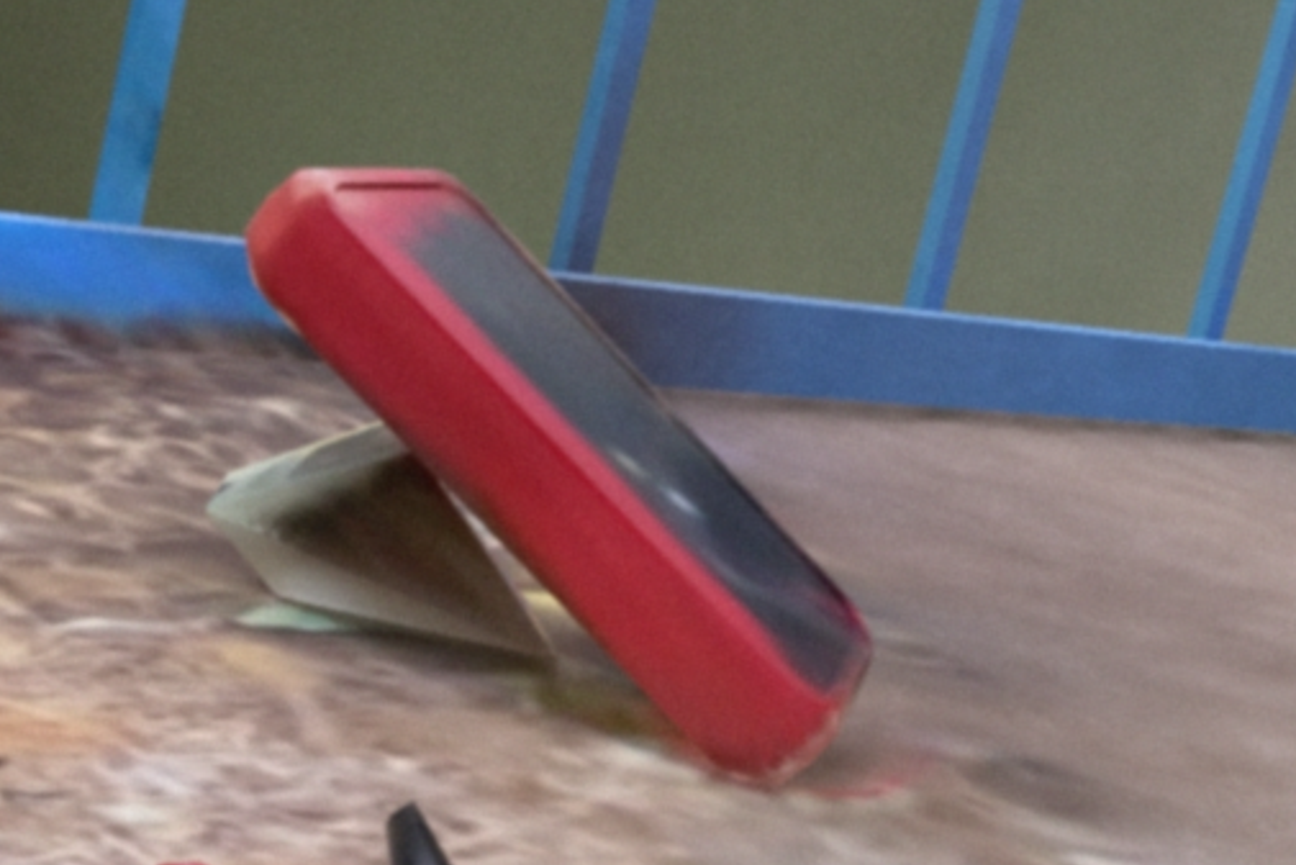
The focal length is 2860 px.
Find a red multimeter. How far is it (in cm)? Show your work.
Position in the image: (699, 555)
Edge pixels: (246, 255), (725, 772)
Size in pixels = √((725 − 246)² + (772 − 255)²) = 705 px
Actual size ≈ 17.4 cm
Distance = focal length × actual size / size in pixels = 2860 × 17.4 / 705 = 70.6 cm
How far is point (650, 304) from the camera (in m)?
1.177
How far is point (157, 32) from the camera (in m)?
1.011
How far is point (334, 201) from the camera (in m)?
0.700
